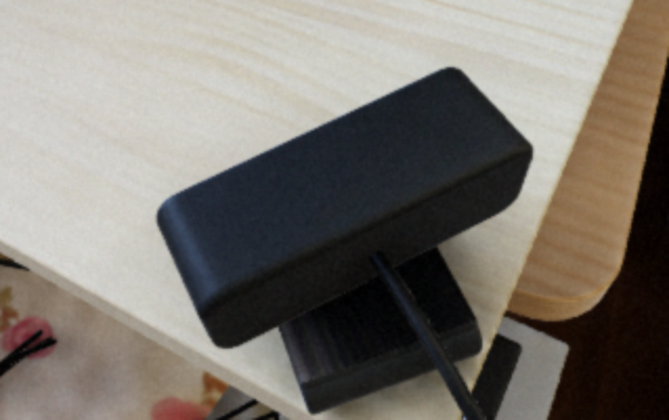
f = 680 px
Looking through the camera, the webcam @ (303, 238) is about 5.3 inches away.
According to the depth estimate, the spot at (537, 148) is 7.9 inches from the camera.
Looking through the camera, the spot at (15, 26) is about 9.4 inches away.
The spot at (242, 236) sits 5.4 inches from the camera.
